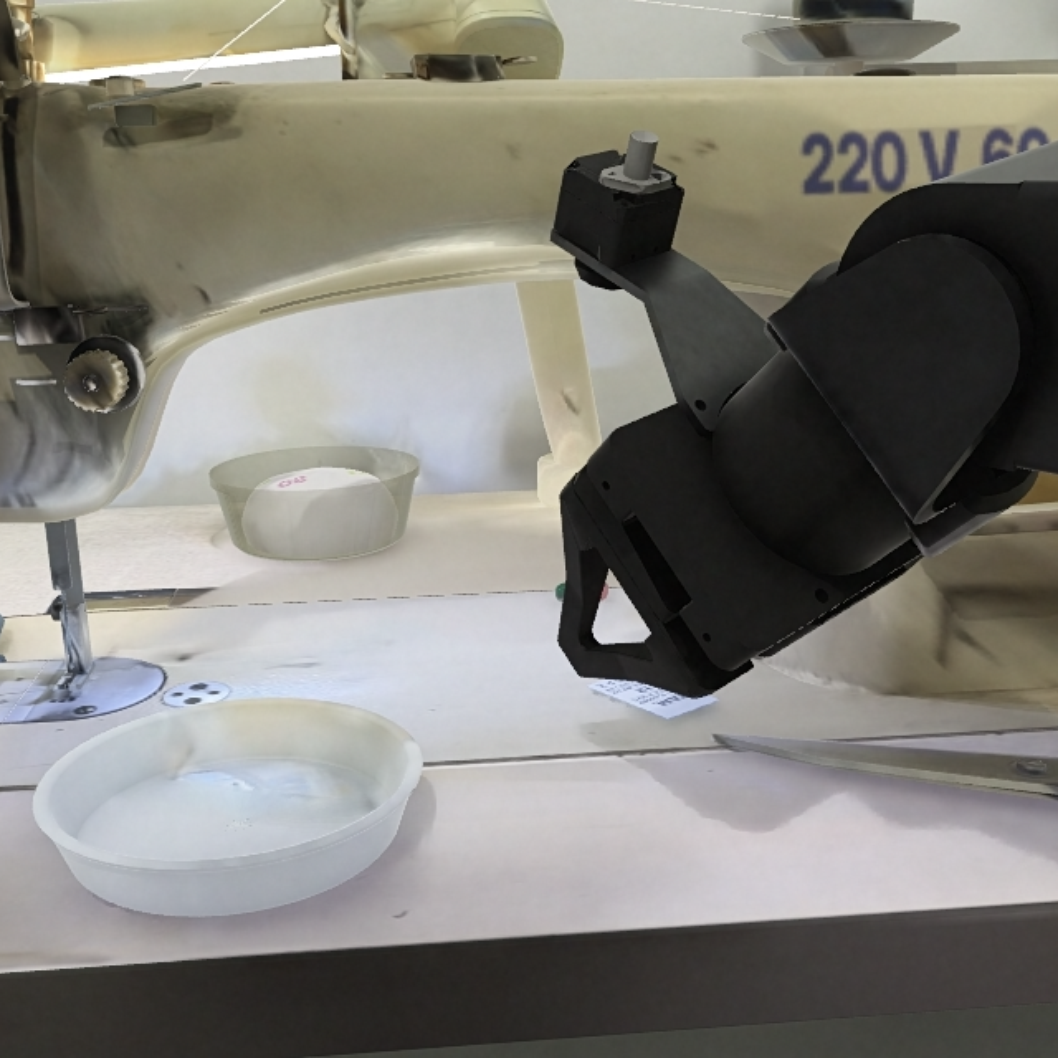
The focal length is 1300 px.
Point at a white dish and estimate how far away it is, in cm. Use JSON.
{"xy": [199, 834], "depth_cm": 37.7}
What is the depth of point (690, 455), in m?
0.328
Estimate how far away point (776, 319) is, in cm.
28.4
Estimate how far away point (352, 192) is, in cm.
42.6
